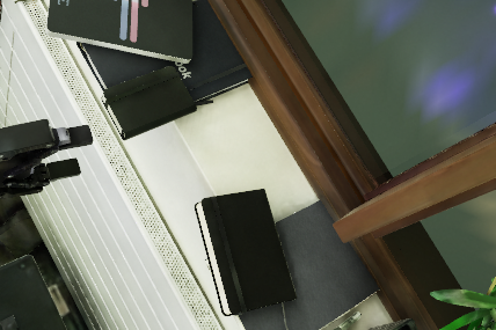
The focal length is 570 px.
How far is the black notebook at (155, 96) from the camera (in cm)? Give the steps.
True size: about 7.0 cm
Edge pixels: (146, 74), (166, 123)
Apparent size = sqrt((166 - 146)^2 + (123 - 74)^2) = 53 px
Depth = focal length * true size / apparent size = 570 * 7.0 / 53 = 75.3 cm
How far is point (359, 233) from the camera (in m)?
0.694
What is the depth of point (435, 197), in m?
0.577
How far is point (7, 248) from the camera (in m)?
1.609
